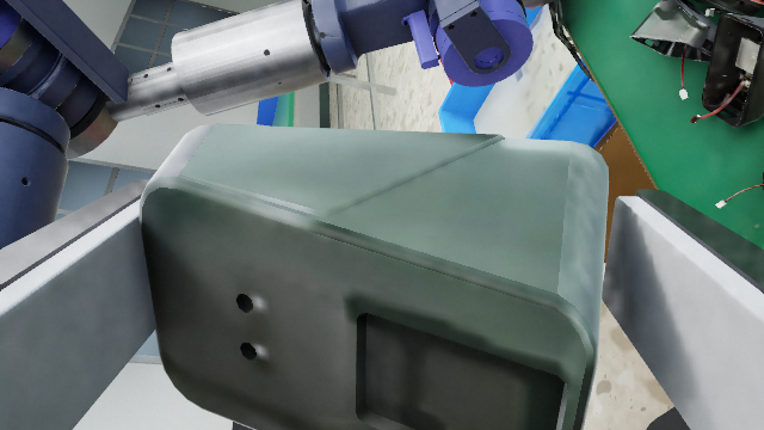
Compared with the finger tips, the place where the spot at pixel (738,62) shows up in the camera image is higher.
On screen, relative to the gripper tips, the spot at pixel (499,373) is lower.
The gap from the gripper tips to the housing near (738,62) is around 379 mm.
